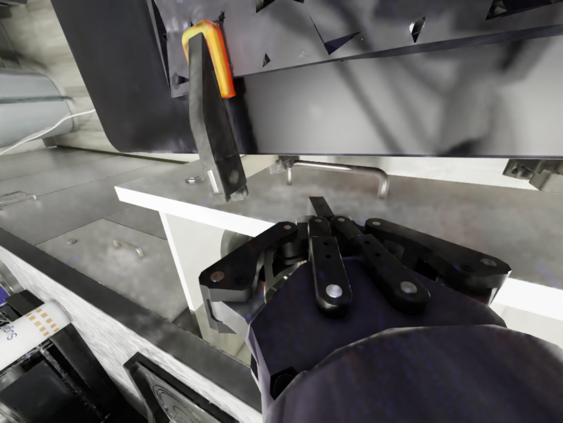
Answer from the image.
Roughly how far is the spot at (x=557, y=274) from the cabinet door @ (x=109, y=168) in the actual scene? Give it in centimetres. 164.7 cm.
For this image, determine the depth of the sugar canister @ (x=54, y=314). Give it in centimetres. 51.2 cm.
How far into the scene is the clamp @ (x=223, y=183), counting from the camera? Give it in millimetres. 144 mm.
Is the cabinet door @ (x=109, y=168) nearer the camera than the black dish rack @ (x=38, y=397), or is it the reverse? The black dish rack.
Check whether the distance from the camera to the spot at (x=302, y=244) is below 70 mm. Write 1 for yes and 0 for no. 0
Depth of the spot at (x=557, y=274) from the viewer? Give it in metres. 0.120 m.
